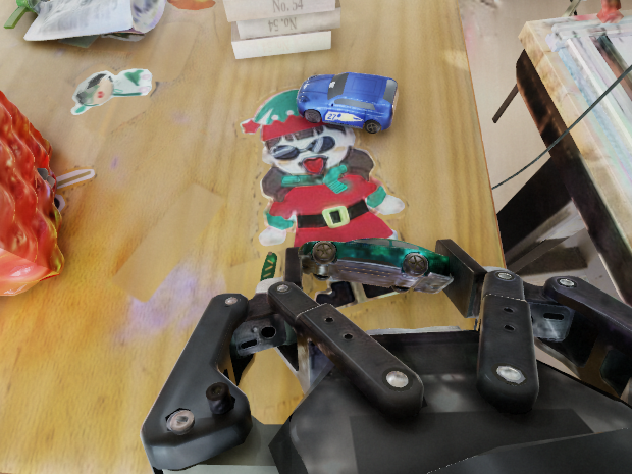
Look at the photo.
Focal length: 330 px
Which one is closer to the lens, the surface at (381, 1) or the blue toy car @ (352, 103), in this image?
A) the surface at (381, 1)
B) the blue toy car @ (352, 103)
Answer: B)
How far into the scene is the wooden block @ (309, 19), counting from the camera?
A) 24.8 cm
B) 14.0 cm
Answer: A)
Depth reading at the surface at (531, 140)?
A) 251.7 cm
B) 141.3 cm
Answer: B)
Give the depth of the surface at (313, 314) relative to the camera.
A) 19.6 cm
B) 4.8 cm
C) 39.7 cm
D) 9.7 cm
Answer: D)
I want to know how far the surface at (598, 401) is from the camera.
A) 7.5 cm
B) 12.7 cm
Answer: A)
